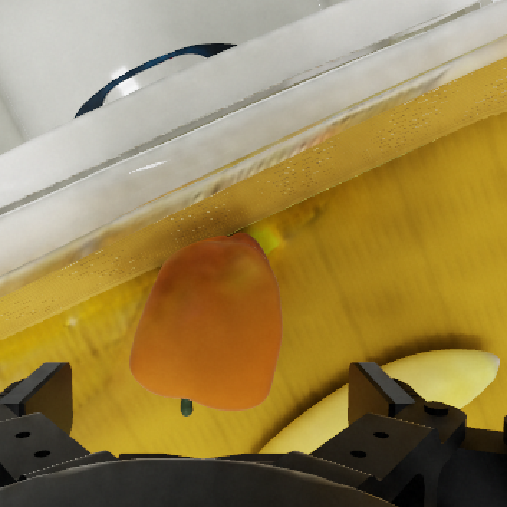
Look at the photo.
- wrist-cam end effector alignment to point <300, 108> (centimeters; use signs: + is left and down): -4, -10
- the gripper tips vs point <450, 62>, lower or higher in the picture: lower
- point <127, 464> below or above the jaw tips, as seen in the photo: below
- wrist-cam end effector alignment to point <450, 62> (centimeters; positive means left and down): -8, -11
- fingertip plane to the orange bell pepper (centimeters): 5
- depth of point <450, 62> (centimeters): 18
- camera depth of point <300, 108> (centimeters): 25
